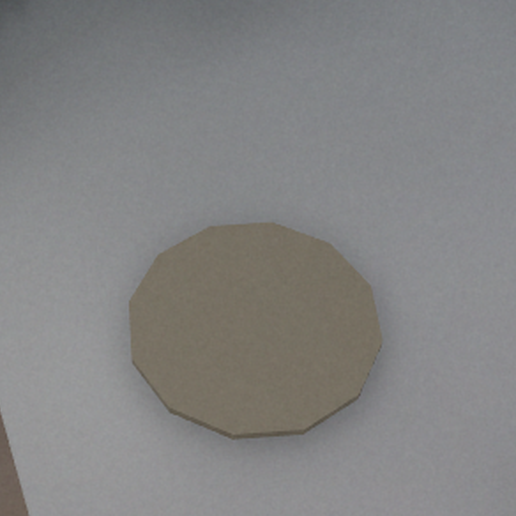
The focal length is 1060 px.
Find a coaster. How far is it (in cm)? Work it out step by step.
Pixel: (237, 350)
Opposite edges: (130, 338), (377, 322)
Span in pixels = sqrt((377 - 130)**2 + (338 - 322)**2) = 248 px
Actual span ~ 7.3 cm
Depth = focal length * actual span / span in pixels = 1060 * 7.3 / 248 = 31.2 cm
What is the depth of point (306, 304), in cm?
31.6
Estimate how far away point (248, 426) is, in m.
0.292
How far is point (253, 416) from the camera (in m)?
0.294
